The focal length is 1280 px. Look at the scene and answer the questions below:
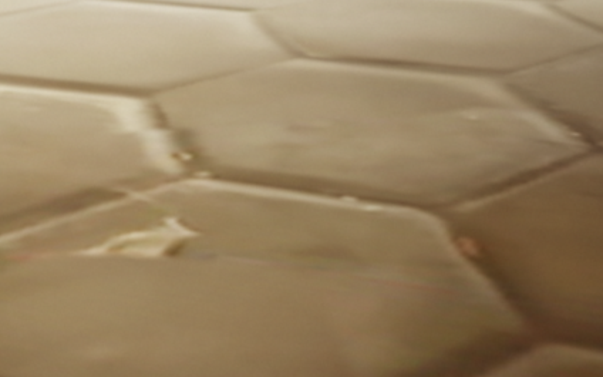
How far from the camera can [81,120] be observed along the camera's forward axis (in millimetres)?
494

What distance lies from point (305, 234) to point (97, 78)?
0.592 feet

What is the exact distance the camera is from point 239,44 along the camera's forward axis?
23.63 inches

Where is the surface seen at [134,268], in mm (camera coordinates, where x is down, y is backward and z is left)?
(23, -373, 49)

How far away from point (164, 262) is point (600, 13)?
0.369m

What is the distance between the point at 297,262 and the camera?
38.0 cm

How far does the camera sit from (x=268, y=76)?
0.554 metres

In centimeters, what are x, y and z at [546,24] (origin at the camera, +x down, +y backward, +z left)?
(-8.1, -64.7, -12.2)

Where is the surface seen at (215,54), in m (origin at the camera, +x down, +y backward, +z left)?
(-0.061, -0.583, 0.039)

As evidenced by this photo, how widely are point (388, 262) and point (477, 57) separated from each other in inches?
9.01

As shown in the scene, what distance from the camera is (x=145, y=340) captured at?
0.333 metres

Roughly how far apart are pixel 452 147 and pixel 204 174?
9.5 cm

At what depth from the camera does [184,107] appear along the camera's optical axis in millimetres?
511

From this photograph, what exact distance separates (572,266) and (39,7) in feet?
1.210

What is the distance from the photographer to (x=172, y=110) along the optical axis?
0.508 metres

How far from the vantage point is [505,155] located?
0.469 meters

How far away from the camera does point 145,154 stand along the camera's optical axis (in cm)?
46.1

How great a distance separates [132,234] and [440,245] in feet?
0.310
